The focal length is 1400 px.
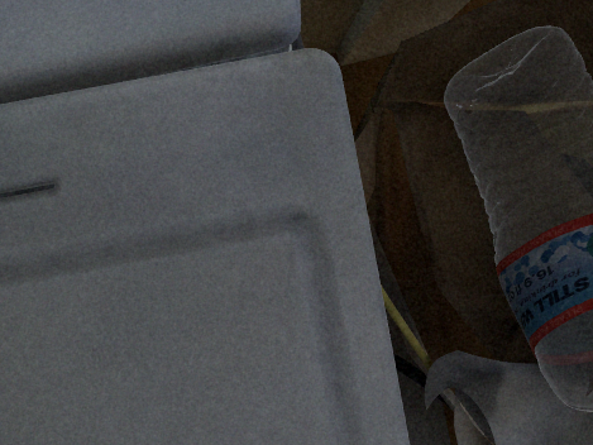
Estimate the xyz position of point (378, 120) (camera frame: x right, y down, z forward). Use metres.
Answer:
(0.039, -0.048, 0.670)

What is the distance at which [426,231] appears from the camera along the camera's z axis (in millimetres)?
658

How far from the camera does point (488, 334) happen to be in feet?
2.118

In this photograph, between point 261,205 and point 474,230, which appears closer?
point 261,205

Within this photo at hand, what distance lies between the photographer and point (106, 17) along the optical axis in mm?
444

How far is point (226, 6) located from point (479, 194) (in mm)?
241

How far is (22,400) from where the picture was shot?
0.453 meters

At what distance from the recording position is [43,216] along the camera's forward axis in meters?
0.455

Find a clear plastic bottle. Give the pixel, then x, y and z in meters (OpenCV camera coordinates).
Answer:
(550, 147), at (0.110, -0.032, 0.610)

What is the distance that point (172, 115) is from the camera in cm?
45.8

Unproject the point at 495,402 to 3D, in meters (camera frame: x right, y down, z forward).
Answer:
(0.083, 0.076, 0.590)

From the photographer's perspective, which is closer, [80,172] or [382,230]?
[80,172]

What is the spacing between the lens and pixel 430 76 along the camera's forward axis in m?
0.652

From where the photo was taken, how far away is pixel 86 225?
456mm

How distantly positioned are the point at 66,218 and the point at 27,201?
0.014 metres

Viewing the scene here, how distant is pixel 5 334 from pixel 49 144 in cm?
6.4
